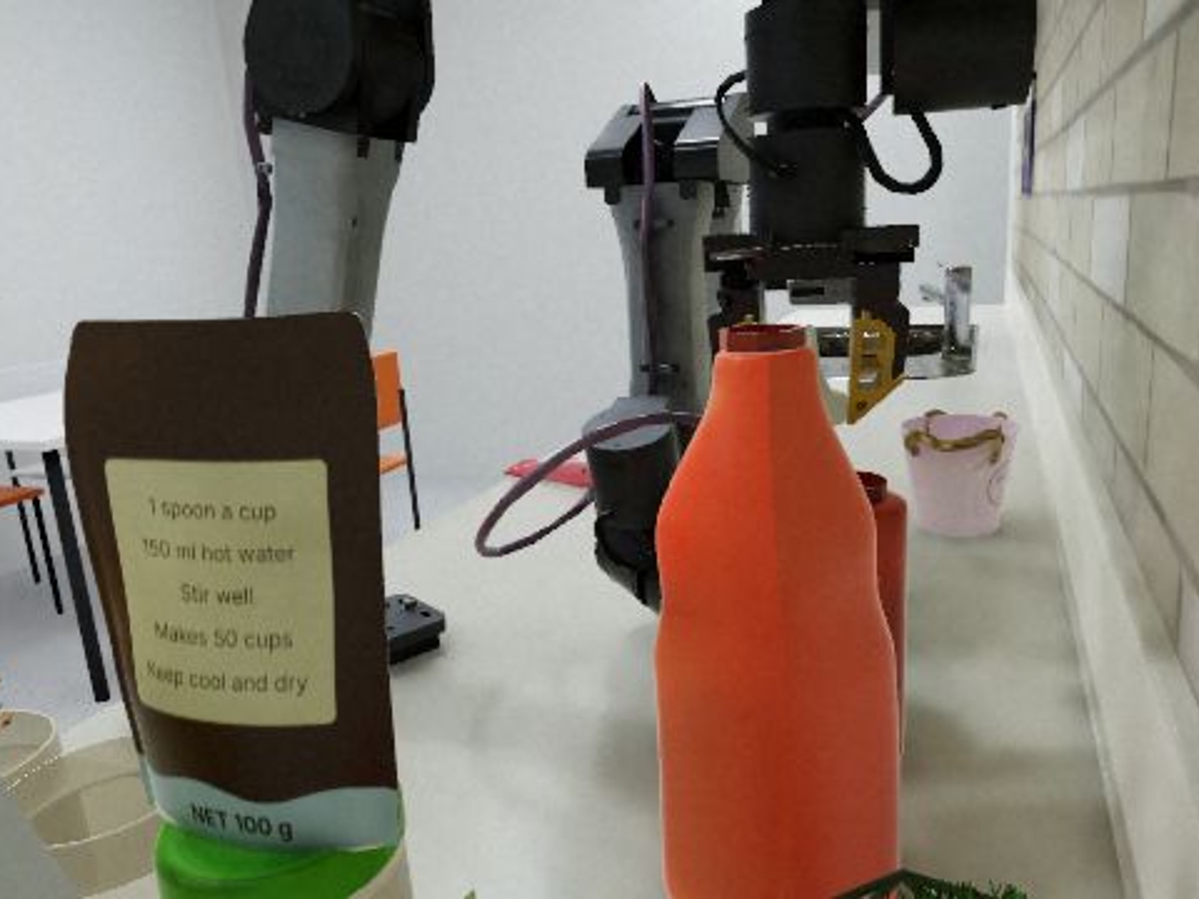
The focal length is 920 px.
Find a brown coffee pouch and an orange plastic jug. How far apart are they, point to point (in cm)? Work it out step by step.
Brown coffee pouch: pixel (201, 520), depth ≈ 29.4 cm
Orange plastic jug: pixel (810, 730), depth ≈ 32.3 cm
Offset in the image plane ≈ 21.4 cm
Depth offset = 32.3 - 29.4 = 2.9 cm
Total distance = √(offset in the image plane² + depth offset²) = √(21.4² + 2.9²) = 21.6 cm
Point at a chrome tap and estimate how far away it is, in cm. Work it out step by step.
Pixel: (955, 335)
Edges: (945, 262), (945, 358)
Span in the image = 358 - 262 = 96 px
Actual span ≈ 18.8 cm
Depth = focal length × actual span / span in the image = 920 × 18.8 / 96 = 180.2 cm
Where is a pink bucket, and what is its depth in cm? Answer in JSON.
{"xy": [945, 488], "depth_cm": 79.3}
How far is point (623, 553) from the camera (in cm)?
58.8
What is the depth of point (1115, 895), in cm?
38.1
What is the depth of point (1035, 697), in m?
0.536
